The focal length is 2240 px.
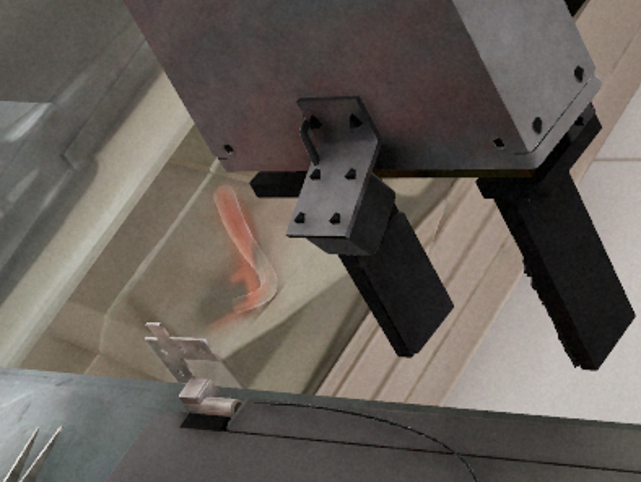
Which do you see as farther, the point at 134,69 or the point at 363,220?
the point at 134,69

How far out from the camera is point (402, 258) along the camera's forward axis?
0.808 metres

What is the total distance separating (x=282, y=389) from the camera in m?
2.110

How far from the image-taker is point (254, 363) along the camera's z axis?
2.086m

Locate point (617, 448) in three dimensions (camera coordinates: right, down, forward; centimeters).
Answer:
(9.9, 6.9, 75.3)

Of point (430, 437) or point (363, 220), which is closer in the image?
point (363, 220)

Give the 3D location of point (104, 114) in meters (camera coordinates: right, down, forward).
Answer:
(-0.202, -0.118, 2.094)

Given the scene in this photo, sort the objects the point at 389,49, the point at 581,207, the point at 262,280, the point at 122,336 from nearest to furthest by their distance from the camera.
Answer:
the point at 389,49
the point at 581,207
the point at 262,280
the point at 122,336

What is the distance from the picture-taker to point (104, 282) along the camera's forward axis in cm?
227.1

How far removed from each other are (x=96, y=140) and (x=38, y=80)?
14.6 cm

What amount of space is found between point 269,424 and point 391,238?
106mm

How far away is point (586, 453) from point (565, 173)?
0.348 feet

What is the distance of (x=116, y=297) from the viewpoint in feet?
7.345

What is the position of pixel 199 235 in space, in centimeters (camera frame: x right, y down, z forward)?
(-12.1, -0.6, 224.1)

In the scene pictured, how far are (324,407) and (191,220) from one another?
1.431 m

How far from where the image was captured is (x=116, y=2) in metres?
2.236

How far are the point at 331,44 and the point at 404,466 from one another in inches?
6.92

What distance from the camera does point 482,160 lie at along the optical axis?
70.5cm

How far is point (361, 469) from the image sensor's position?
81.9cm

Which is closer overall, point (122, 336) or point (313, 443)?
point (313, 443)

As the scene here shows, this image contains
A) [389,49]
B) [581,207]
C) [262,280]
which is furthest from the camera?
[262,280]

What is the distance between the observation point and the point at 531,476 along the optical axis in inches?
30.24

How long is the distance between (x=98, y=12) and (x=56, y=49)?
0.058 m
